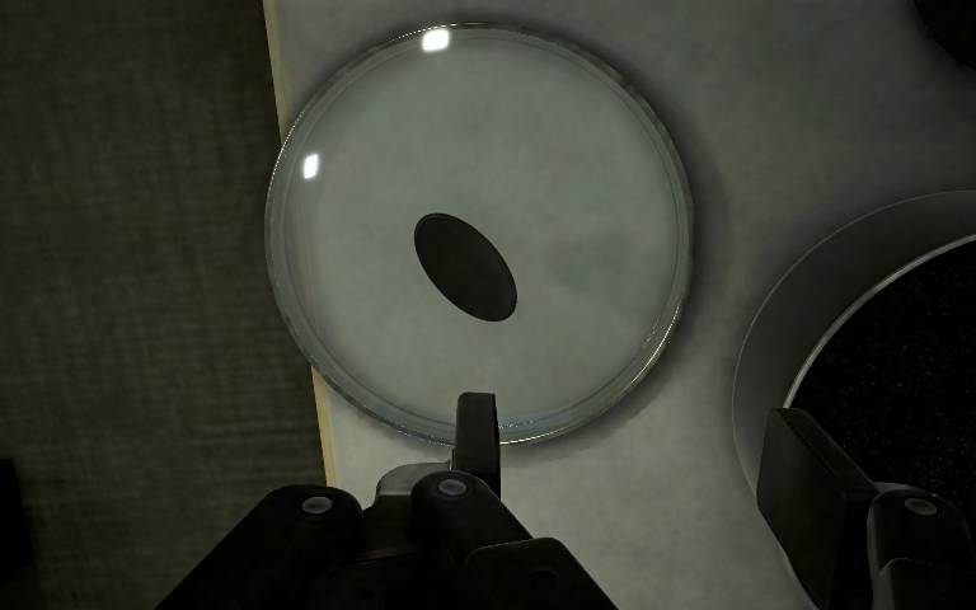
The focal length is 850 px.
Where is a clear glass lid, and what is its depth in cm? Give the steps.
Position in the image: (561, 252)
Opposite edges: (264, 235), (695, 235)
Apparent size = 695 − 264 = 431 px
Real size ≈ 23.2 cm
Depth = focal length × real size ÷ apparent size = 850 × 23.2 ÷ 431 = 45.8 cm
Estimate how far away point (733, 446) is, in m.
0.491
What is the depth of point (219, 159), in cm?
92.5
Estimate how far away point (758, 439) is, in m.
0.403
